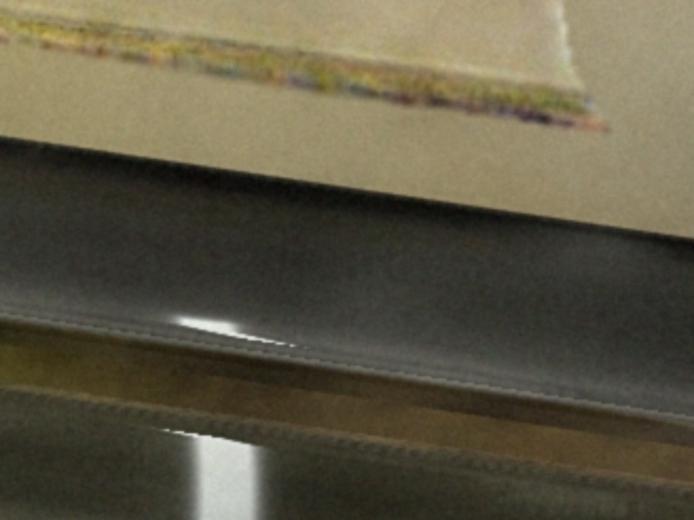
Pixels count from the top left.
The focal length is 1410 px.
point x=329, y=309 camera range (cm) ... 17.2
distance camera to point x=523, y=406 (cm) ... 17.9
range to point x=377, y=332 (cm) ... 17.2
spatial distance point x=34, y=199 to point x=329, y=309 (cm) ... 3.9
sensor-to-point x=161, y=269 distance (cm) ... 17.3
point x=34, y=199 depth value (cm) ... 17.5
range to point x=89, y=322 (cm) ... 17.2
